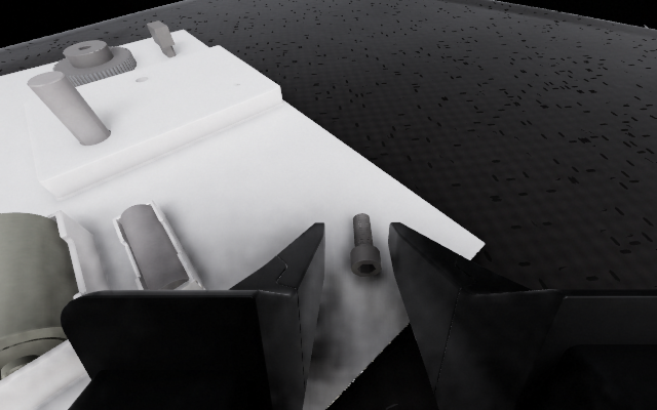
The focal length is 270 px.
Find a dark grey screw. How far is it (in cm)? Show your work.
Pixel: (369, 265)
Edge pixels: (365, 214), (365, 276)
Size in pixels = 276 − 214 = 62 px
Physical size ≈ 2.9 cm
Depth = focal length × physical size ÷ size in pixels = 270 × 2.9 ÷ 62 = 12.6 cm
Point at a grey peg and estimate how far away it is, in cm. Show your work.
Pixel: (76, 115)
Edge pixels: (57, 118), (82, 96)
Size in pixels = √((82 − 57)² + (118 − 96)²) = 33 px
Physical size ≈ 1.7 cm
Depth = focal length × physical size ÷ size in pixels = 270 × 1.7 ÷ 33 = 13.9 cm
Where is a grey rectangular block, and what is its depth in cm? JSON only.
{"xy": [165, 38], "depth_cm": 25.3}
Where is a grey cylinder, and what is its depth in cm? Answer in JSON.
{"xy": [171, 274], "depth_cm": 10.4}
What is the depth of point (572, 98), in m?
0.216
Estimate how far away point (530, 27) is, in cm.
31.5
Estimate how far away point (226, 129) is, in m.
0.188
